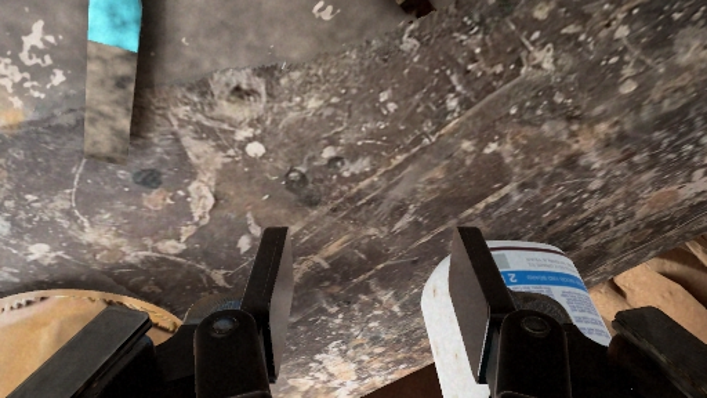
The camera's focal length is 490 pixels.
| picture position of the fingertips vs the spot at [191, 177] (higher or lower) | Lower. |
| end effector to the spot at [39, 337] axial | 13.3 centimetres. |
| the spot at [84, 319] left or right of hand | Left. |
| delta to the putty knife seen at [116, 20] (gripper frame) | Left 10.6 centimetres / up 5.1 centimetres / forward 10.1 centimetres. |
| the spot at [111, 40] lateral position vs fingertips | Left 11.2 centimetres. |
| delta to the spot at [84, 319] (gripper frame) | Left 19.6 centimetres / down 15.6 centimetres / forward 15.0 centimetres. |
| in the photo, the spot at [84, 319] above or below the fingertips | Below. |
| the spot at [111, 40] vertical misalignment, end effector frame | Up 4.2 centimetres. |
